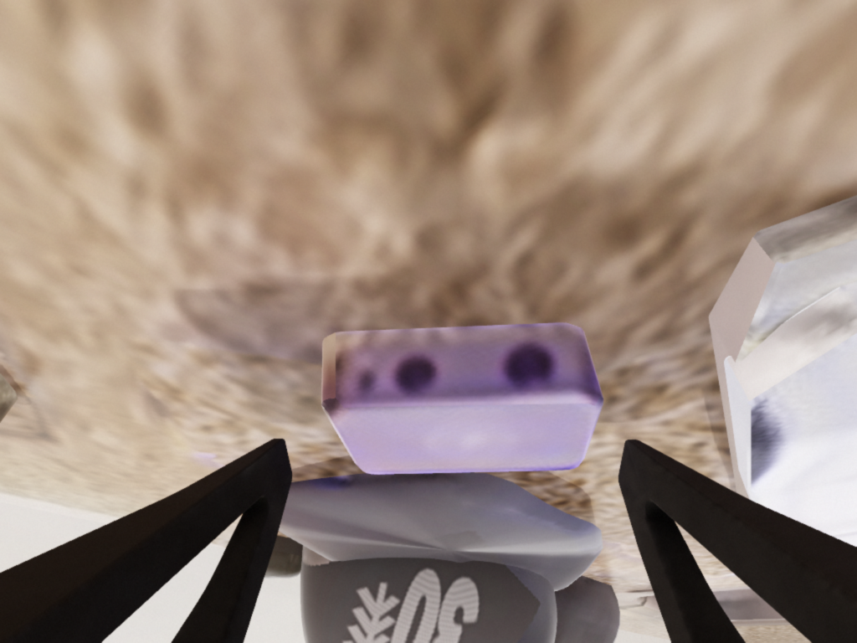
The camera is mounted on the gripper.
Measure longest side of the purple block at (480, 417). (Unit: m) 0.068 meters.
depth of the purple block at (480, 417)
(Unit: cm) 10.4 centimeters.
